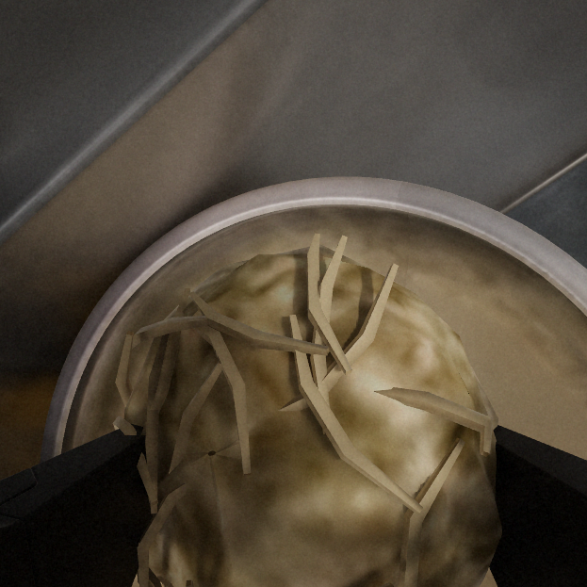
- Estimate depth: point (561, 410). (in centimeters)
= 20.3
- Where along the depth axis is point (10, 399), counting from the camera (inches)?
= 9.9
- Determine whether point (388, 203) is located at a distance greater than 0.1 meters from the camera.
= Yes.
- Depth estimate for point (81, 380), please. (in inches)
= 8.7
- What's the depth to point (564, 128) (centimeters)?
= 33.4
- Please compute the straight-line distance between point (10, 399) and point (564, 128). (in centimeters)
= 34.2
